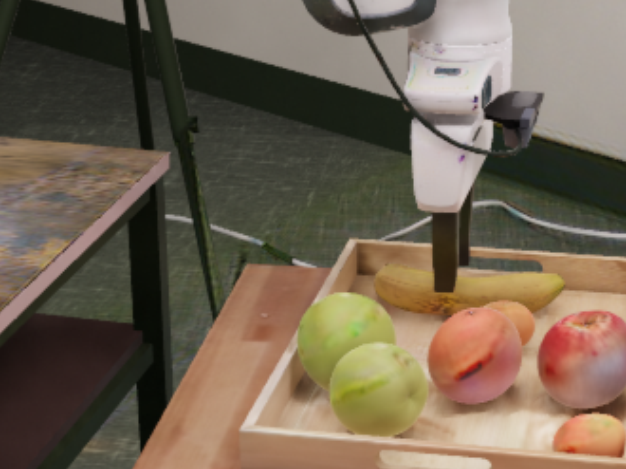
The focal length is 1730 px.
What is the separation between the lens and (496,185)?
3.433m

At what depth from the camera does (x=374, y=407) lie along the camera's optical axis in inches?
50.69

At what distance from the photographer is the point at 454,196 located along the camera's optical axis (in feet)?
4.634

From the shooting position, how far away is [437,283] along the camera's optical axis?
4.949 ft

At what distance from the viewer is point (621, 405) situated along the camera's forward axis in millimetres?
1378

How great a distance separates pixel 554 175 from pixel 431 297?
184.3 cm

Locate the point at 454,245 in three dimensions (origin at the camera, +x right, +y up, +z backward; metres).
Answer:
(0.121, -0.010, -1.477)

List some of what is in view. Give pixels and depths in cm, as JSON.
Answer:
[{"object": "red apple", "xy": [590, 356], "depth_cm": 133.2}, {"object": "large reddish-orange fruit", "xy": [469, 359], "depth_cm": 134.8}]

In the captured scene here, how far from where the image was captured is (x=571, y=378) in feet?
4.399

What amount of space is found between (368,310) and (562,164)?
1994 millimetres

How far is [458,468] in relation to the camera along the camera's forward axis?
1.281m

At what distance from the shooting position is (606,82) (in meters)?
3.196

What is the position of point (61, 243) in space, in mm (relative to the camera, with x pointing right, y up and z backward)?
(-211, -8, -1465)
